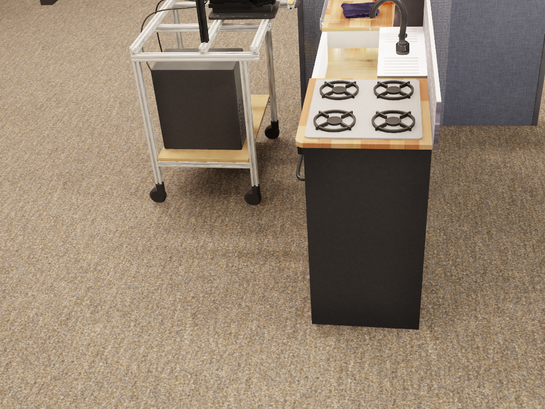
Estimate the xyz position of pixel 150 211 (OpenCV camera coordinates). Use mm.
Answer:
(-385, 23, 2219)

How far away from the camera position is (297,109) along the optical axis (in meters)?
2.726

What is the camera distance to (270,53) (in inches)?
92.53

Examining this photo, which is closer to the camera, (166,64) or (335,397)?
(335,397)

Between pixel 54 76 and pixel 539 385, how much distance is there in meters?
2.444

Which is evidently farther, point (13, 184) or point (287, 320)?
point (13, 184)

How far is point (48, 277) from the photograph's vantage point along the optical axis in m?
1.983

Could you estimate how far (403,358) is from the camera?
64.94 inches

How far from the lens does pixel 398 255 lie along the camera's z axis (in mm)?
1598

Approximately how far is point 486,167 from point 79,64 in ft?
6.315

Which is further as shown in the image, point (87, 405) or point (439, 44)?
point (439, 44)

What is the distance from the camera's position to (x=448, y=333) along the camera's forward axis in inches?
67.09

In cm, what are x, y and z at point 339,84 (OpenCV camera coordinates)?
(15.8, -28.5, 166.0)

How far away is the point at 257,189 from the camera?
2.165 meters

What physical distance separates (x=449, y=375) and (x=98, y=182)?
4.438 ft

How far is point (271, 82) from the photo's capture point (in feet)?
7.932

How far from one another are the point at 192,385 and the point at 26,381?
0.404 meters

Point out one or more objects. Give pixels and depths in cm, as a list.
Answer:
- purple rag (358, 12): 202.2 cm
